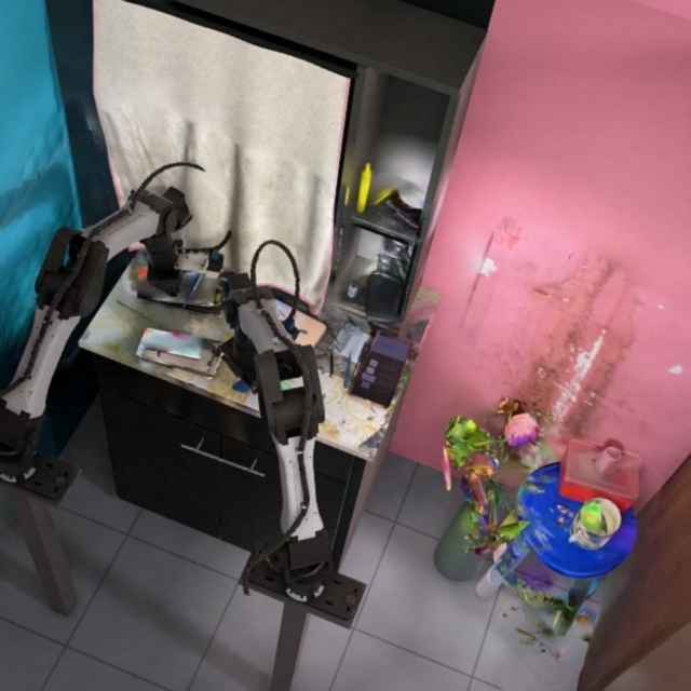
Input: How far does point (73, 685) lie from the point of view of this shot? Use a full sentence.
Output: Point (73, 685) lies at roughly 2.38 meters from the camera.
Input: How far does the translucent pink lid at (576, 465) lie from the point of view of this shot? Use a full sentence.
Output: The translucent pink lid at (576, 465) lies at roughly 2.37 meters from the camera.
Input: How far does the phone component at (195, 351) lie from the point of view of this shot? Use a full sentence.
Output: The phone component at (195, 351) lies at roughly 2.05 meters from the camera.
Input: How far does the pink cup at (606, 462) lie from the point of view of this shot? Use a full sentence.
Output: The pink cup at (606, 462) lies at roughly 2.34 meters from the camera.
Input: How far does the blue round stool at (570, 555) lie from the point of view of this shot? Use a full sentence.
Output: The blue round stool at (570, 555) lies at roughly 2.33 meters from the camera.
Input: How far does the black cabinet at (234, 425) lie from the point of view of this shot? Use a full sentence.
Output: The black cabinet at (234, 425) lies at roughly 2.09 meters from the camera.
Input: How distant is point (659, 648) from the blue round stool at (570, 555)? Use a full sentence.
Output: The blue round stool at (570, 555) and point (659, 648) are 0.31 meters apart.
